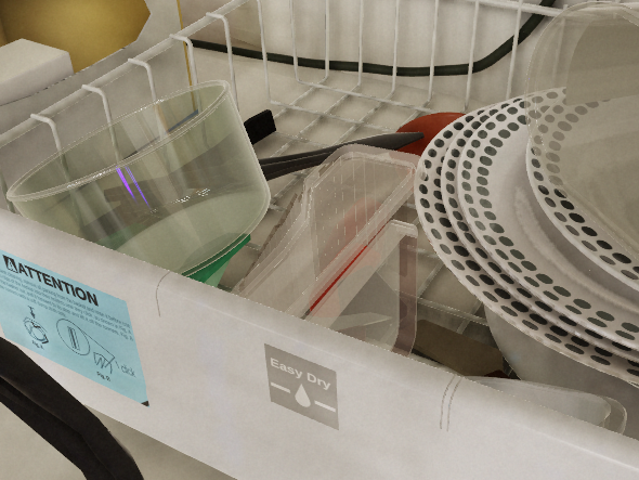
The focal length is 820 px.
Prompt: What's the z-distance of the small white block located at <7, 75> from the camera (centimeters)?
Response: 56 cm

Prompt: Is it the white panel located at <275, 401> or point <435, 233> that's closer to the camera?
Response: the white panel located at <275, 401>

Prompt: Is the camera closer to point <143, 63> than to point <24, 344>?
Response: no

